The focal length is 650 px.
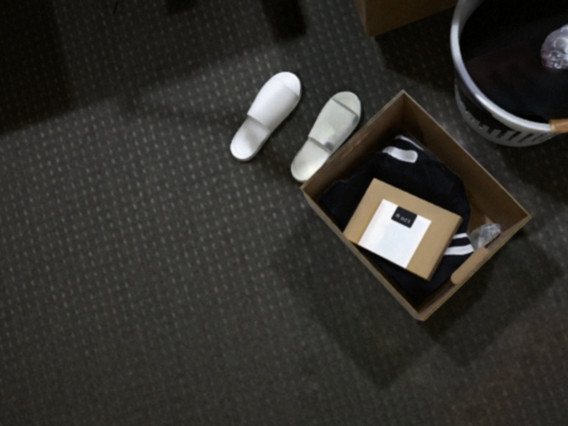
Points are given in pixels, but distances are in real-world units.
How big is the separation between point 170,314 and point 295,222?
41.0cm

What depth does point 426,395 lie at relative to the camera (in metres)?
1.614

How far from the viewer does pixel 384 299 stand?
65.15 inches

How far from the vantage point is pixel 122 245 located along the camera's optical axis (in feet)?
5.791

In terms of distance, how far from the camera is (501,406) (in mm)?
1587

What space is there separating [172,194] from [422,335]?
0.749 metres

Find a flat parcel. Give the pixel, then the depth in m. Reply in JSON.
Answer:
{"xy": [415, 225], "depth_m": 1.499}

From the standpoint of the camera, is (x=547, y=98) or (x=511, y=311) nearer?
(x=547, y=98)

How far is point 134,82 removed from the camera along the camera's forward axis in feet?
5.963

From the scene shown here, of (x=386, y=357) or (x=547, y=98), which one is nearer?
(x=547, y=98)

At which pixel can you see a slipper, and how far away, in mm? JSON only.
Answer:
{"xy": [336, 113], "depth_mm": 1665}

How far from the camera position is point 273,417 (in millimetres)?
1656

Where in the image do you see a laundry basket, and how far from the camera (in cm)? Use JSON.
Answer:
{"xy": [461, 8], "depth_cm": 136.5}

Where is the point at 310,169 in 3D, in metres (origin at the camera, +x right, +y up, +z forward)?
(0.068, 0.114, 1.701)

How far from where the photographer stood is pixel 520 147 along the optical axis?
1.655 metres

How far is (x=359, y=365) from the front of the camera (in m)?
1.644

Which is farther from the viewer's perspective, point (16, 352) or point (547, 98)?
point (16, 352)

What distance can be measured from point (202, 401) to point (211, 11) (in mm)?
1057

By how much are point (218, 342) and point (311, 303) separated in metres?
0.262

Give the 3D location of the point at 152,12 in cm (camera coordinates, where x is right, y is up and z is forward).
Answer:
(-37.2, 56.4, 183.6)
